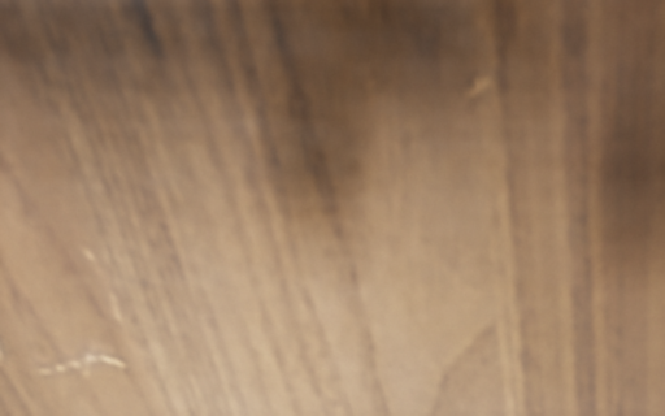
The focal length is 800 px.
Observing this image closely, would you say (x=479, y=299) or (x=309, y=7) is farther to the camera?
(x=479, y=299)

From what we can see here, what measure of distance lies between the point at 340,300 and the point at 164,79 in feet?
0.201

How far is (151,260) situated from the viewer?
0.168m

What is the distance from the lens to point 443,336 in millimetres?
179

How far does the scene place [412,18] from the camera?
14.0 centimetres

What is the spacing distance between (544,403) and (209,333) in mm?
81

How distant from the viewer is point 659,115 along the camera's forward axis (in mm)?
150

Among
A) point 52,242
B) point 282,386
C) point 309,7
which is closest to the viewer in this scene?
point 309,7

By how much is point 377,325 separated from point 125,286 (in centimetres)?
5.6

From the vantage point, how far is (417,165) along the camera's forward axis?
0.156 m

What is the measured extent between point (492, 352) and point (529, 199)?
4.1cm

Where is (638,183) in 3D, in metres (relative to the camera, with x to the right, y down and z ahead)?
(0.061, -0.005, 0.158)

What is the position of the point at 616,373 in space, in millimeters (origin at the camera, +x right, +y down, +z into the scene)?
(66, 39, 185)

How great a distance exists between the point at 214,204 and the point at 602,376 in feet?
0.323

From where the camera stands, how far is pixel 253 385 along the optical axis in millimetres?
187

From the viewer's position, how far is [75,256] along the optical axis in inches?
6.58

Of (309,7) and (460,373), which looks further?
(460,373)

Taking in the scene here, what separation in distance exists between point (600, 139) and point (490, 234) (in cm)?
2.9

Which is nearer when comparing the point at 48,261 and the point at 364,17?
the point at 364,17

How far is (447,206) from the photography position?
0.527 ft

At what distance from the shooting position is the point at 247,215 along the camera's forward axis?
162mm

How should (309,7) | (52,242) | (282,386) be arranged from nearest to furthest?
(309,7) → (52,242) → (282,386)

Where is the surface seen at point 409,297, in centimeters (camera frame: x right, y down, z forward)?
(1.7, 1.9, 17.3)
